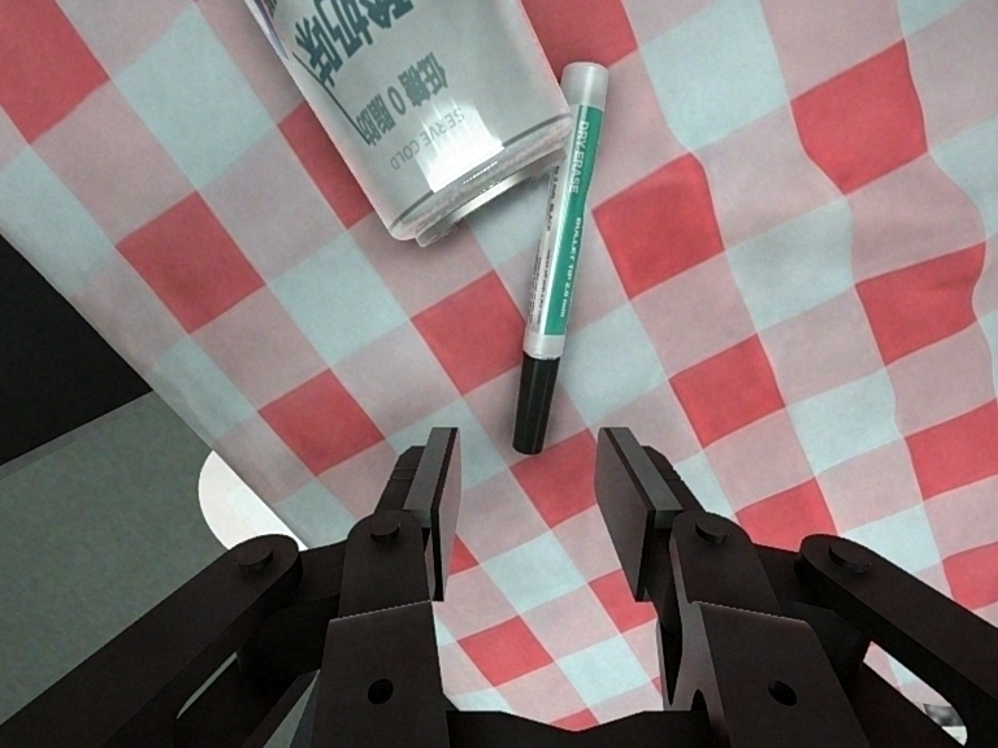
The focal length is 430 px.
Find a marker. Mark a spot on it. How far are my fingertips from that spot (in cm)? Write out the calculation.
Where the fingertips would meet: pixel (530, 469), depth ≈ 11.2 cm
Marker: pixel (551, 270), depth ≈ 16.1 cm
Forward = object depth - fingertip depth = 16.1 - 11.2 = 4.9 cm
Right of the fingertips ≈ 1.1 cm
Down from the fingertips ≈ -6.3 cm
Total distance = √(forward² + right² + down²) = √(4.9² + 1.1² + (-6.3)²) = 8.1 cm
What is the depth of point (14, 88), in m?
0.15
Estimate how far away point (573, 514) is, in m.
0.21
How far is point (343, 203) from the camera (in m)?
0.16
